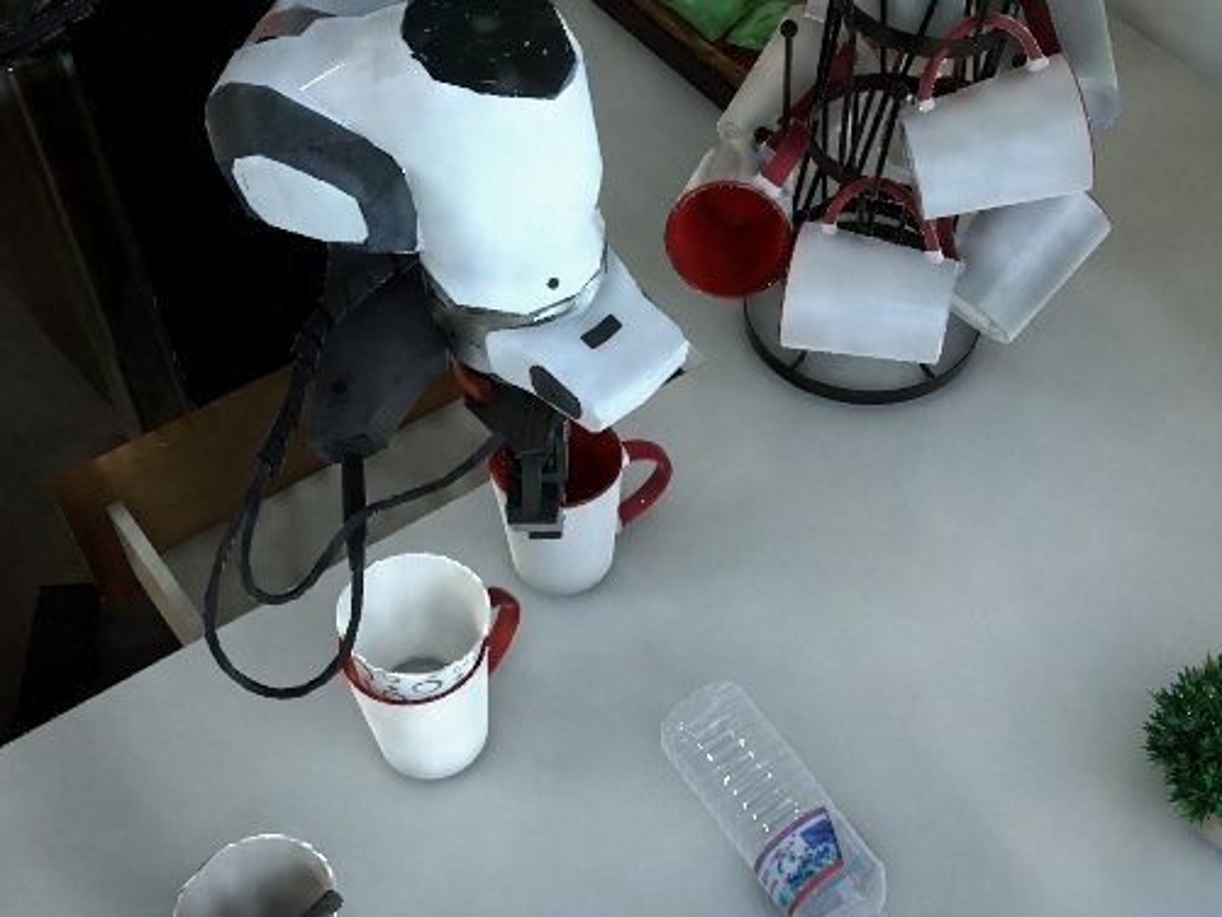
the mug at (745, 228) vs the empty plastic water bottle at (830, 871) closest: the empty plastic water bottle
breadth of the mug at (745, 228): 82 mm
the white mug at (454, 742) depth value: 1015 mm
